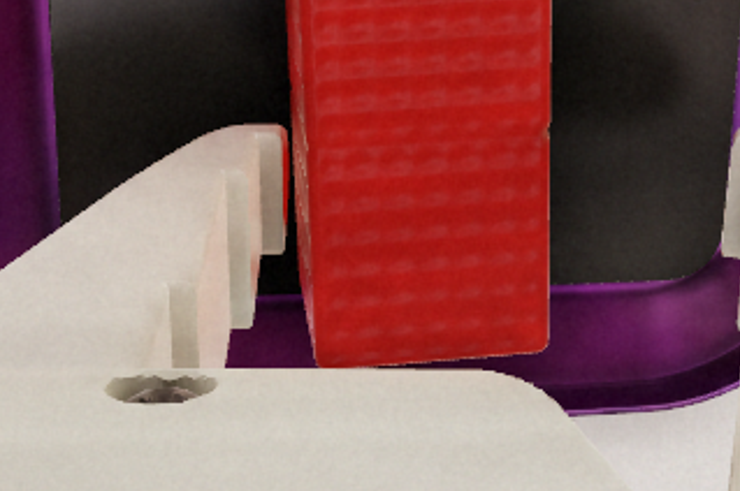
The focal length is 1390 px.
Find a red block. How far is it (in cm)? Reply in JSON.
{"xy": [404, 31], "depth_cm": 11.0}
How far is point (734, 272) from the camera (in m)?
0.14
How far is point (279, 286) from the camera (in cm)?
13.8
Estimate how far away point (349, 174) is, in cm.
11.3
